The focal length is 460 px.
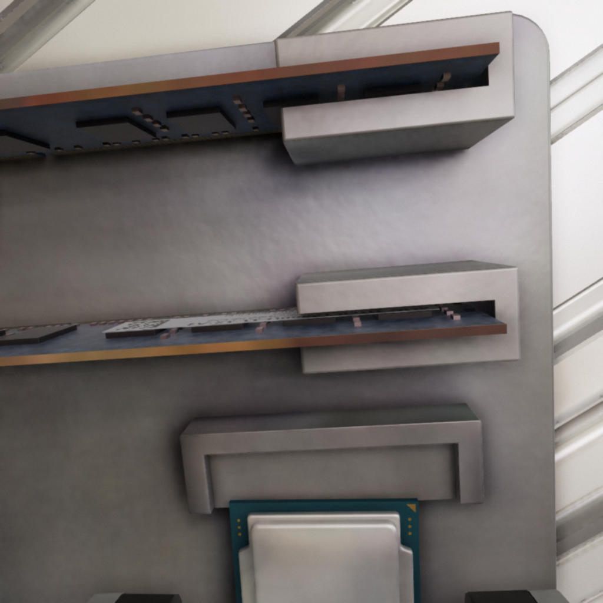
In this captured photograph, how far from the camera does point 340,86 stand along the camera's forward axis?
0.064 m

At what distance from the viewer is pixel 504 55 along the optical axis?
6.4 cm

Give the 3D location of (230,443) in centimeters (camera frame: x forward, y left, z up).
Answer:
(8.9, 1.4, -2.8)

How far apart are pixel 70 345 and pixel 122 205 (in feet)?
0.112

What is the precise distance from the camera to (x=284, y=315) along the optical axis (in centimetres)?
7.7

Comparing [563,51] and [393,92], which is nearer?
[393,92]

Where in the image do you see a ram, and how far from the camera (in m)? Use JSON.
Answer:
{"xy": [106, 337], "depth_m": 0.075}

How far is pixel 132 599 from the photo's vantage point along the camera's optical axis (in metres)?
0.077

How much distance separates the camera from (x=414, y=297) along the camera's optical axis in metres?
0.070

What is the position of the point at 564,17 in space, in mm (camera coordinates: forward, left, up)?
(90, -52, 56)

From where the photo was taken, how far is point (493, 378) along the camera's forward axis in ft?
0.304

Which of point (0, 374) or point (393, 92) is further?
point (0, 374)

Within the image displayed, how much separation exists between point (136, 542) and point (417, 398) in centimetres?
7.1

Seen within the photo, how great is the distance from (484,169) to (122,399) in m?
0.088

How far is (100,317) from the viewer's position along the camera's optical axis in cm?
9.7

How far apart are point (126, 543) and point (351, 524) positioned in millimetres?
53

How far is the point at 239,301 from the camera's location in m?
0.094
